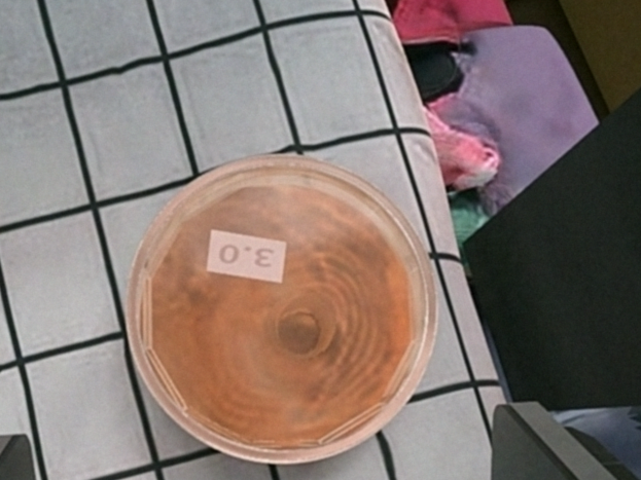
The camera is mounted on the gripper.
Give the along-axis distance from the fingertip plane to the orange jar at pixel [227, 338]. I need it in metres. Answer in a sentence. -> In the pointing direction, the distance still to close between the jaws and the orange jar at pixel [227, 338] is 0.062m.
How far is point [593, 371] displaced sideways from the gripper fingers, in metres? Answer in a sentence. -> To line the gripper up with point [593, 371], it needs to move 0.204m to the right.
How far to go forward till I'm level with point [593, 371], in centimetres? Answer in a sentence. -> Moving straight along its axis, the tool tip reaches the level of point [593, 371] after 29.1cm.
